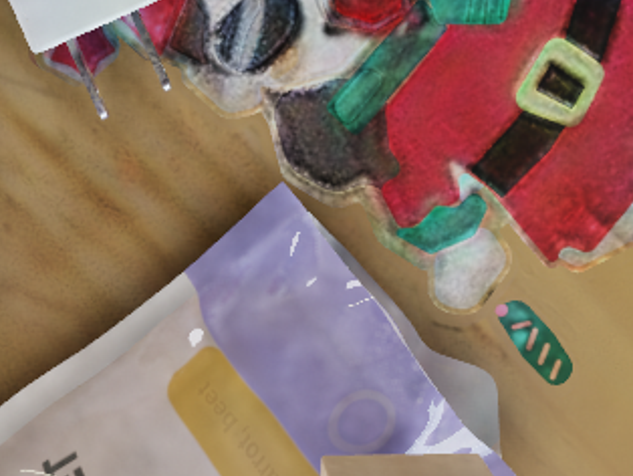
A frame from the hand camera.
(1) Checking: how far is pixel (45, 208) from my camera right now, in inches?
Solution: 11.2 in
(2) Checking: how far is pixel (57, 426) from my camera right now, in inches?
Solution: 11.0 in
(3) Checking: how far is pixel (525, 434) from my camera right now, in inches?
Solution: 11.8 in
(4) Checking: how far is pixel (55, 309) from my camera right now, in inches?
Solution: 11.4 in
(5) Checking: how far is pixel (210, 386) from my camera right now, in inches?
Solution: 10.8 in
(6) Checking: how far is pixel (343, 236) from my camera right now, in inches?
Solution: 11.4 in
